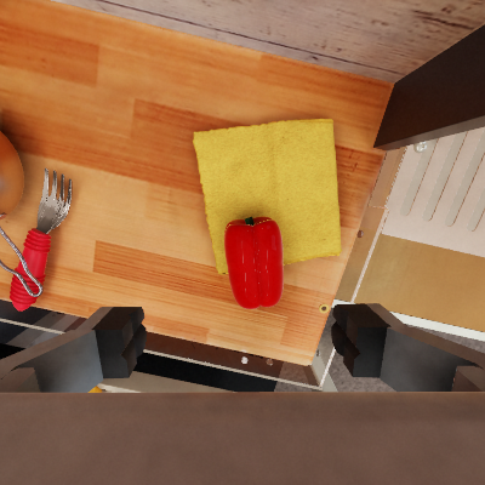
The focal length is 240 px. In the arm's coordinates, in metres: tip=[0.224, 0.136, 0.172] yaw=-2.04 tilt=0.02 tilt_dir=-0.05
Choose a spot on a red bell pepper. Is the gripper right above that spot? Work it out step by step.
Red bell pepper: at (262, 262)
Spot straight below the gripper: (236, 259)
Offset right in the image ≈ 0.019 m
Offset up in the image ≈ -0.002 m
Image right, in the arm's axes = (cos(yaw), sin(yaw)) = (cos(-2.04), sin(-2.04)) = (-0.452, -0.892)
Image up, in the arm's axes = (-sin(yaw), cos(yaw)) = (0.892, -0.452)
Move = offset right * image right + offset up * image up = 0.019 * (-0.452, -0.892) + (-0.002) * (0.892, -0.452) = (-0.010, -0.016) m
Target = tip + move = (0.224, 0.136) + (-0.010, -0.016) = (0.214, 0.120) m
Distance to move = sqrt((-0.010)^2 + (-0.016)^2) = 0.019 m
Lined up (within 0.02 m)? 0.019 < 0.02, so yes
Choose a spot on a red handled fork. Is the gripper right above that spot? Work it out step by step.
Red handled fork: at (35, 249)
Spot straight below the gripper: (236, 259)
Offset right in the image ≈ -0.173 m
Offset up in the image ≈ 0.002 m
Image right, in the arm's axes = (cos(yaw), sin(yaw)) = (cos(-2.04), sin(-2.04)) = (-0.452, -0.892)
Image up, in the arm's axes = (-sin(yaw), cos(yaw)) = (0.892, -0.452)
Move = offset right * image right + offset up * image up = -0.173 * (-0.452, -0.892) + 0.002 * (0.892, -0.452) = (0.080, 0.153) m
Target = tip + move = (0.224, 0.136) + (0.080, 0.153) = (0.304, 0.289) m
Distance to move = sqrt(0.080^2 + 0.153^2) = 0.173 m
Lined up (within 0.02 m)? 0.173 >= 0.02, so no
